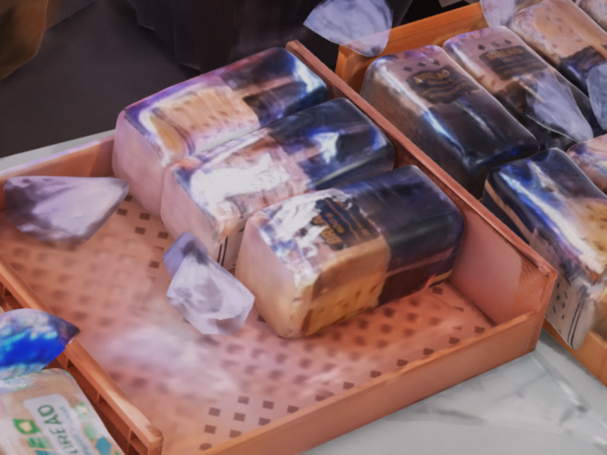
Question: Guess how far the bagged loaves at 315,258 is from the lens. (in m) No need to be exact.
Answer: 2.4 m

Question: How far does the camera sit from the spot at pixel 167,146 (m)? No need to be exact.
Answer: 2.5 m

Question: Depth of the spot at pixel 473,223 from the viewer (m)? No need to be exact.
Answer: 2.5 m

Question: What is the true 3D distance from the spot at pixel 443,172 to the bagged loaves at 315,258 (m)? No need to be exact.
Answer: 0.2 m

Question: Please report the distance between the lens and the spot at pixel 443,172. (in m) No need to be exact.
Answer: 2.5 m

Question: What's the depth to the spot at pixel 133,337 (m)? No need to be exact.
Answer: 2.4 m

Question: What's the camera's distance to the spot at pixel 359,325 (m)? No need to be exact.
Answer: 2.5 m

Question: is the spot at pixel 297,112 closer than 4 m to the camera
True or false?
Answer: true

